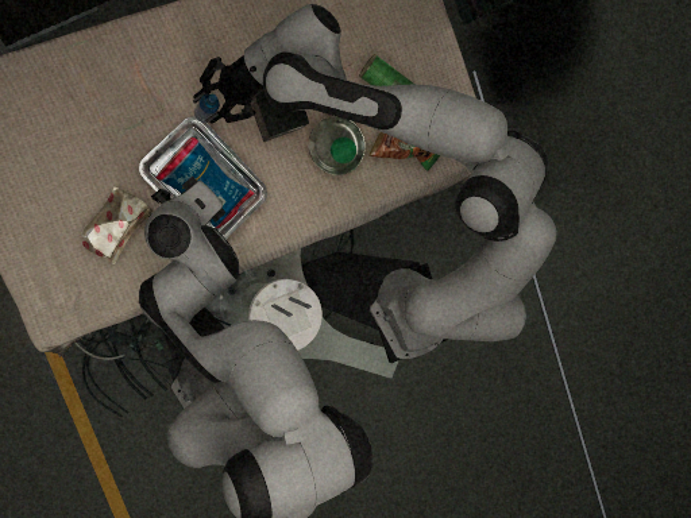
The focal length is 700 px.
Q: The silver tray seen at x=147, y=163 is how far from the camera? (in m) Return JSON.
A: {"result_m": 1.54}
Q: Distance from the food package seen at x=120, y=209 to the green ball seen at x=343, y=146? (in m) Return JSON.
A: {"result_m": 0.52}
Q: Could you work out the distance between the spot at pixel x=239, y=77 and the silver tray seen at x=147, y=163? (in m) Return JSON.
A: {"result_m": 0.34}
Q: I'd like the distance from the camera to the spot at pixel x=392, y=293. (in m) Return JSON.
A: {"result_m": 1.66}
